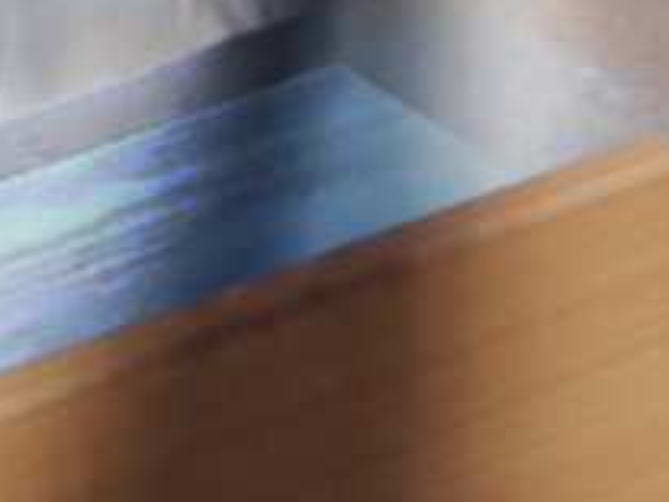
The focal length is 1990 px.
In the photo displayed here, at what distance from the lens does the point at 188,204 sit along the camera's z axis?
0.401 m

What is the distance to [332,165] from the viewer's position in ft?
1.343

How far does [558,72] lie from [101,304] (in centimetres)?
15.0

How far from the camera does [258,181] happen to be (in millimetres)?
406

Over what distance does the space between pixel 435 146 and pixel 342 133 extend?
0.069 ft

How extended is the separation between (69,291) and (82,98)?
0.369 feet

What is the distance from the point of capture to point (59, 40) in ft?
1.998

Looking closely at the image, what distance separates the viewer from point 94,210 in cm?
40.2

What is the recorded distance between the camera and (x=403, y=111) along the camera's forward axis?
42.8 centimetres

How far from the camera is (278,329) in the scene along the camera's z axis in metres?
0.344

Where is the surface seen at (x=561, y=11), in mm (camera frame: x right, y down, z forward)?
(57, -60, 505)

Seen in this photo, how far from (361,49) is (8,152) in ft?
0.308

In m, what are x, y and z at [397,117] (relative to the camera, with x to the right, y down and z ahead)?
(0.013, -0.028, 0.425)

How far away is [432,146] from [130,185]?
6.3 centimetres

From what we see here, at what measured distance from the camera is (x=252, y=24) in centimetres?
62.8

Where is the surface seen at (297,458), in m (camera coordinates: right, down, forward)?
(-0.006, 0.032, 0.312)

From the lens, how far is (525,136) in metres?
0.446
